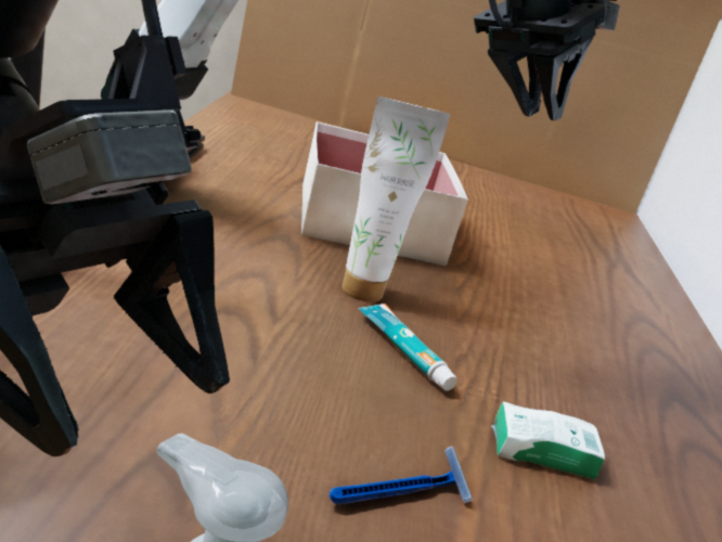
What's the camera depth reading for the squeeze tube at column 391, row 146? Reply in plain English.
The depth of the squeeze tube at column 391, row 146 is 794 millimeters.

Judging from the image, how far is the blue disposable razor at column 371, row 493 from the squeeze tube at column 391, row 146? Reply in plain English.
Straight-line distance, the blue disposable razor at column 371, row 493 to the squeeze tube at column 391, row 146: 374 millimeters.

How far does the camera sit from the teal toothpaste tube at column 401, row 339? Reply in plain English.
From the lens, the teal toothpaste tube at column 401, row 339 is about 759 millimeters away.

